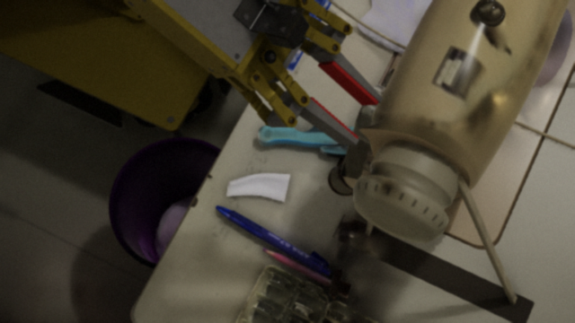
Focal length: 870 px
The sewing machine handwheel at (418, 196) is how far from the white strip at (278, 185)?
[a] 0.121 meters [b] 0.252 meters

b

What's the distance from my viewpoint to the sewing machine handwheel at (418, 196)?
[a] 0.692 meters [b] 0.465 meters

a

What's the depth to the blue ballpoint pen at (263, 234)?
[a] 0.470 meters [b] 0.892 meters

b

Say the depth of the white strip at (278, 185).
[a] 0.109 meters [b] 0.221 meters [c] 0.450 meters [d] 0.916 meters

d

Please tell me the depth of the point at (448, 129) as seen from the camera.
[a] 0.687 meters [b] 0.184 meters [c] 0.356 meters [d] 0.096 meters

a

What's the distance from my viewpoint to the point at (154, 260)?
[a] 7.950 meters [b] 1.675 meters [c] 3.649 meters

b

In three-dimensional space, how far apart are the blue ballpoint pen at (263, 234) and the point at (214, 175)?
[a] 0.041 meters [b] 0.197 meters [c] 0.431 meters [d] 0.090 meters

d

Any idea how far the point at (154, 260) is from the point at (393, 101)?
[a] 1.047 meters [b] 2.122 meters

a

